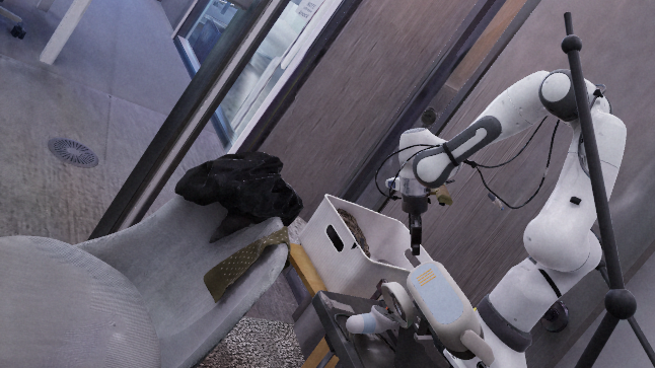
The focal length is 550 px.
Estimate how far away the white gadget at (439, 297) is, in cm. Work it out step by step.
Physical size ≈ 19.4 cm
Opposite edges: (419, 264), (477, 357)
Size in the image = sqrt((477 - 419)^2 + (357 - 264)^2) = 110 px
Distance from the camera = focal length * physical size / size in the image = 550 * 19.4 / 110 = 97.0 cm
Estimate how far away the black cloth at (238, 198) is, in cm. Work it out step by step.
Physical size ≈ 18.7 cm
Opposite edges: (229, 154), (245, 226)
Size in the image = sqrt((245 - 229)^2 + (226 - 154)^2) = 74 px
Distance from the camera = focal length * physical size / size in the image = 550 * 18.7 / 74 = 139.0 cm
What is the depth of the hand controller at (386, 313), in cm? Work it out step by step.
Physical size ≈ 10.7 cm
Opposite edges: (367, 333), (407, 293)
Size in the image = sqrt((407 - 367)^2 + (333 - 293)^2) = 57 px
Distance from the camera = focal length * physical size / size in the image = 550 * 10.7 / 57 = 103.2 cm
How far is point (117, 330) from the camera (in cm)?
120.9
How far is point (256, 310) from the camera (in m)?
2.388
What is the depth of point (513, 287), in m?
1.169
